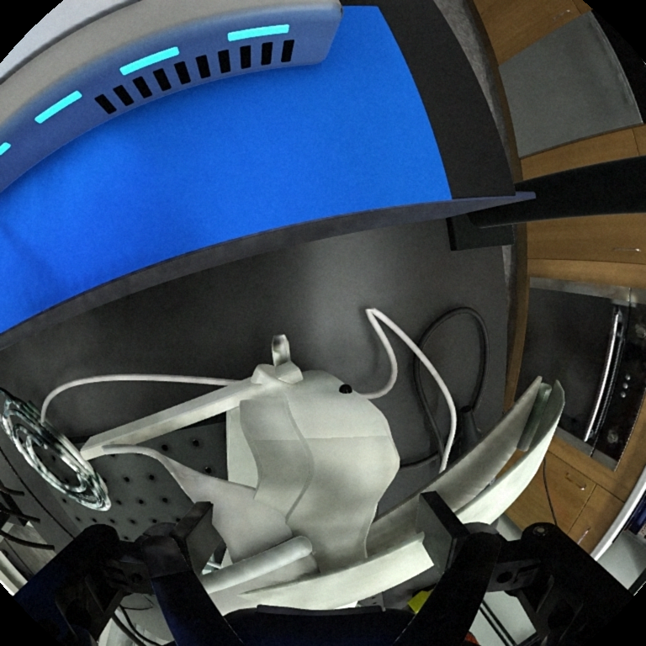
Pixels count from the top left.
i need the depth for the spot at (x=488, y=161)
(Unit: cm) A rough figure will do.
10 centimetres.
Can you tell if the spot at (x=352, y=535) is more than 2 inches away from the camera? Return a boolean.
True
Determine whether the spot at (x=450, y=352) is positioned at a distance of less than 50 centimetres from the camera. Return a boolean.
True
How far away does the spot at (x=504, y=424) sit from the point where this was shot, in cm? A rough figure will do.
12 centimetres.
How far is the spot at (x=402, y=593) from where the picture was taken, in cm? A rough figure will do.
29 centimetres.
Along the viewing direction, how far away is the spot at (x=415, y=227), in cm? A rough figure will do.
19 centimetres.
